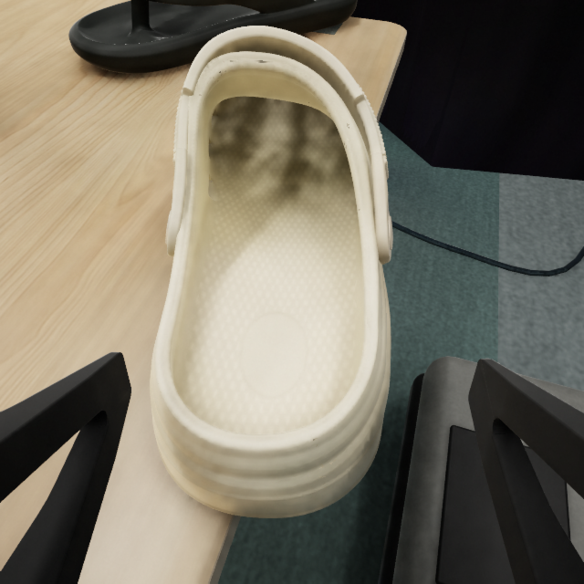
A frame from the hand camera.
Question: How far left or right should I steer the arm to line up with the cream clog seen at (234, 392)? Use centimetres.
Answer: The side-to-side move that centers the gripper on the cream clog seen at (234, 392) is 2.2 cm left.

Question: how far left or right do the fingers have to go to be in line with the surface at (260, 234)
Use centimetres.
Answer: The left/right gap between the gripper fingers and the surface at (260, 234) measures 1.9 cm left.

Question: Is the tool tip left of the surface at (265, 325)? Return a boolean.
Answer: False

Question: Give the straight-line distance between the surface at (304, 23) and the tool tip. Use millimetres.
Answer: Measured from the fingertips, the surface at (304, 23) is 417 mm away.

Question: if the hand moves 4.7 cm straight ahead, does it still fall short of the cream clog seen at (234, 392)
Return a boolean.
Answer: False

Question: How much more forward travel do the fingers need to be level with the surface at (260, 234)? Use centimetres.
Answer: The along-axis distance from the fingertips to the surface at (260, 234) works out to 10.9 cm.

